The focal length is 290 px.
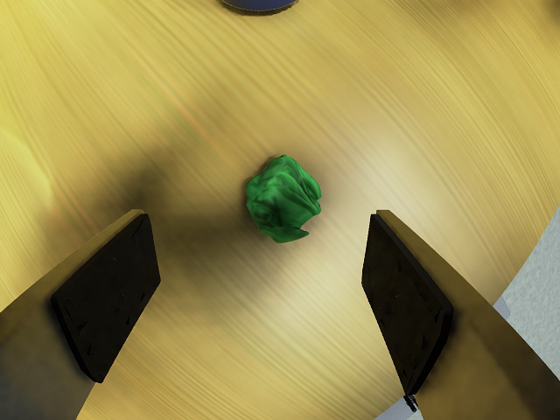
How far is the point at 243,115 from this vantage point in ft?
0.518

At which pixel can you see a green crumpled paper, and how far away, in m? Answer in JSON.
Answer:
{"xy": [284, 191], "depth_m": 0.142}

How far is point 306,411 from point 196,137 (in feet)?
0.648

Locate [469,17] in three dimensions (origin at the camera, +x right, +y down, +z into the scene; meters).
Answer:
(0.151, -0.154, 0.159)

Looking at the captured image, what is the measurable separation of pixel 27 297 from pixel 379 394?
21.5cm

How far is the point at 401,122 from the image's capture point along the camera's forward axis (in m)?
0.161

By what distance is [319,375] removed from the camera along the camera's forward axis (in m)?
0.169

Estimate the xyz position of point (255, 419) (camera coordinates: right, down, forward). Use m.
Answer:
(-0.017, 0.151, 0.169)

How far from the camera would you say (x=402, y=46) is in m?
0.159

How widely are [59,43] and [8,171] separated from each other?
10.6 centimetres

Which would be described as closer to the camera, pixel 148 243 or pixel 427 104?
pixel 148 243

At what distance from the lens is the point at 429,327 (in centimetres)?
4.2

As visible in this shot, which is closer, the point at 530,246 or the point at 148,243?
the point at 148,243

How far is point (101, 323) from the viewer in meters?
0.051

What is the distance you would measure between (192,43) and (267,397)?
0.237 metres

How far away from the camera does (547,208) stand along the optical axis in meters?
0.170

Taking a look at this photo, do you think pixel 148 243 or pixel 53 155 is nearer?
pixel 148 243

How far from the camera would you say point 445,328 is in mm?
38
